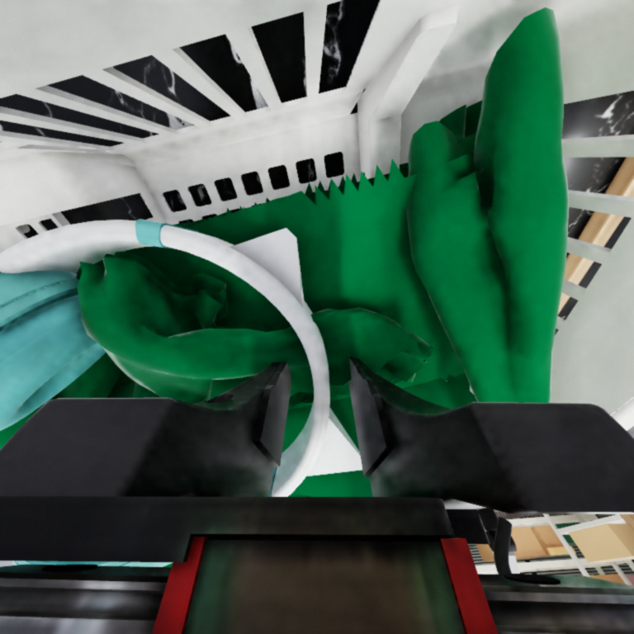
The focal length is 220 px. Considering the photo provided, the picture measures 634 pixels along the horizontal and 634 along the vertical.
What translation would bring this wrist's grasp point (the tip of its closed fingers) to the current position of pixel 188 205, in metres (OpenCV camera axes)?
(-0.098, -0.106, 0.020)

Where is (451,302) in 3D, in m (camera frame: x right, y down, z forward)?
(0.063, -0.007, 0.103)

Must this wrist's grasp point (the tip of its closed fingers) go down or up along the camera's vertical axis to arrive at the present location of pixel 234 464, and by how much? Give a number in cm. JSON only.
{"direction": "down", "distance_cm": 1.7}

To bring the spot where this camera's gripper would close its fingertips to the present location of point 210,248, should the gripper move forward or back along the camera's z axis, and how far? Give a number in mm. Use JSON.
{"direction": "back", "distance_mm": 48}

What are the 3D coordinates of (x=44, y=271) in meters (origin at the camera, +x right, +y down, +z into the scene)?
(-0.120, -0.020, 0.096)

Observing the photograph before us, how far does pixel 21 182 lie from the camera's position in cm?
11.2

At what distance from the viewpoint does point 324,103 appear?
5.00 inches

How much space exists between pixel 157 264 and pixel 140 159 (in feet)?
0.255

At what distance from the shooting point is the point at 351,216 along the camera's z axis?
11.3 centimetres

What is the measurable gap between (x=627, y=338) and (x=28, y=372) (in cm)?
24.7

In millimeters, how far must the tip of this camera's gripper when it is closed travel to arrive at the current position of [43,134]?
235

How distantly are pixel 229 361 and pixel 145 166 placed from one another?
14.6cm

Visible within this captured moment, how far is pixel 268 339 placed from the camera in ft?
0.386

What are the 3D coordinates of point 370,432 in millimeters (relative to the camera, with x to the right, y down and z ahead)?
(22, 48, 90)

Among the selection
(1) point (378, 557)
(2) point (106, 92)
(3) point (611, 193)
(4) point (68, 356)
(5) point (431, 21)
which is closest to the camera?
(1) point (378, 557)

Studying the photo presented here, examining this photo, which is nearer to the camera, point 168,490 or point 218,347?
point 168,490

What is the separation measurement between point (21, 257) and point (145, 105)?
0.124 meters

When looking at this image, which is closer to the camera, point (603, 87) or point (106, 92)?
point (603, 87)

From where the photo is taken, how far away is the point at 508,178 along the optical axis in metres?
0.079

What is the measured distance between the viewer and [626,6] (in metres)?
0.075

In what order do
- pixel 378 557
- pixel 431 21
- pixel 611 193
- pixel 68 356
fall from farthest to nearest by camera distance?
pixel 611 193 → pixel 68 356 → pixel 431 21 → pixel 378 557

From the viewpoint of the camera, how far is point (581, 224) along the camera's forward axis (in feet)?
0.641

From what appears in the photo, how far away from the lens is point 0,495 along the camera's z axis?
0.026 m

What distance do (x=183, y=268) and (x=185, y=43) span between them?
97 millimetres

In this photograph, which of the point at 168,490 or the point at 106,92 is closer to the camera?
the point at 168,490

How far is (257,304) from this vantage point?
0.452 feet

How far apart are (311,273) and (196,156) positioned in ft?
0.369
